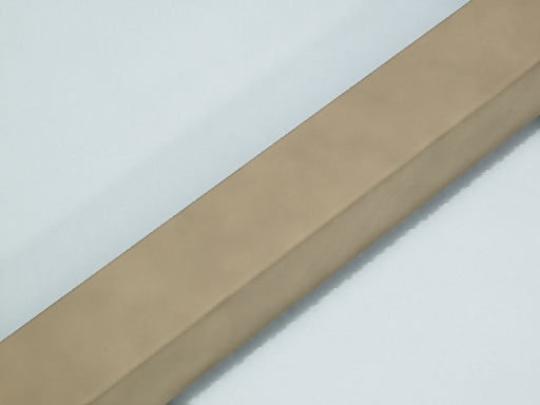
Q1. Please estimate how far pixel (375, 65) lies from pixel (252, 124). I need it in cm. Tell me briefly.
A1. Close to 4.5cm.

Q2. what is distance of pixel (507, 171) to the camera
I need it in cm. Tell me briefly.
A2. Approximately 63.8cm.

Q3. Check whether the distance from the camera to pixel (300, 379) exceeds 100cm.
A3. no

Q4. How far away from the viewer does pixel (447, 50) sit in cm? Tell me briefly.
A4. The depth is 62.1cm.

Q5. Checking: how far is pixel (116, 80) from pixel (300, 379) in cm? Tell me briefly.
A5. About 11.9cm.

Q6. What is the true 3D distance from pixel (507, 171) to pixel (428, 19) in cm? Tell me briefly.
A6. Just about 6.3cm.

Q7. I'd like the distance from the camera to pixel (428, 19). I need it in cm. Tell me briefly.
A7. Close to 67.1cm.

